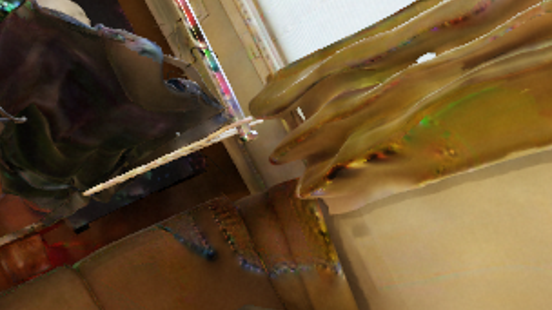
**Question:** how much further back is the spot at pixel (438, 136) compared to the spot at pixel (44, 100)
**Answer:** Roughly 0.37 m.

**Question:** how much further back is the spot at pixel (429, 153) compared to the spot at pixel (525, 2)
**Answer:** Roughly 0.32 m.

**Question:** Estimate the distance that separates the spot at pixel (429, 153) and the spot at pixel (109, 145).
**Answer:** Roughly 0.90 m.

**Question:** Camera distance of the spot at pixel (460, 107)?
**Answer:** Roughly 1.31 m.

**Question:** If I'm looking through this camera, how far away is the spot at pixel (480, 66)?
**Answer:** Roughly 1.30 m.

